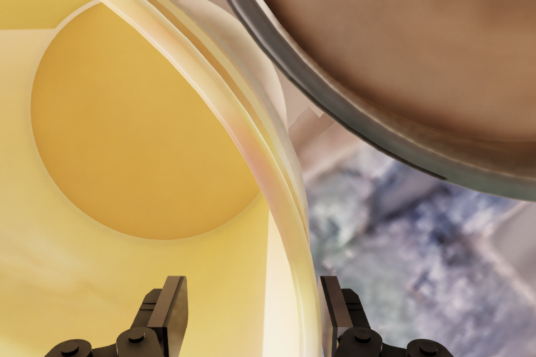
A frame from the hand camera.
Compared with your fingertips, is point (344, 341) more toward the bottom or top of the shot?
bottom
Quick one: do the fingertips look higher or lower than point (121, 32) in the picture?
lower
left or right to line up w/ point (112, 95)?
left
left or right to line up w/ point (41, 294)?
left
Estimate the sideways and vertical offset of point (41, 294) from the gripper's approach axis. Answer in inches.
left 7.8 in and down 5.1 in
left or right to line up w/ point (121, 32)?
left
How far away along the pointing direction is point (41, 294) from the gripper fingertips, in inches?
8.8 in
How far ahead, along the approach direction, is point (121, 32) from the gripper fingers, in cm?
36.6 cm
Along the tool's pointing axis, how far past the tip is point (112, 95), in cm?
36.7 cm
